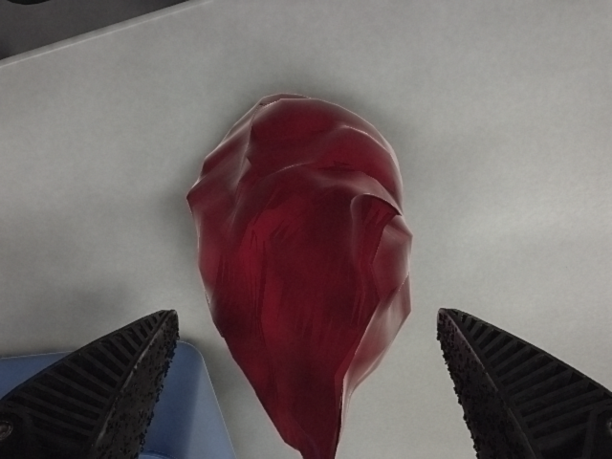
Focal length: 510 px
The estimated depth of the red bag at (278, 202) from the camera is 138 mm.
The nearer to the camera, of the spot at pixel (56, 213) and the spot at pixel (17, 341), is the spot at pixel (56, 213).
The camera sees the spot at pixel (137, 207) at a depth of 218 mm.
Seen from the camera, the spot at pixel (456, 316) lies at a depth of 150 mm.
The straight-line distance between the red bag at (278, 202) and the spot at pixel (138, 258) is 118 mm.
Straight-line distance, the spot at pixel (370, 80) to the spot at pixel (56, 213): 143 mm.
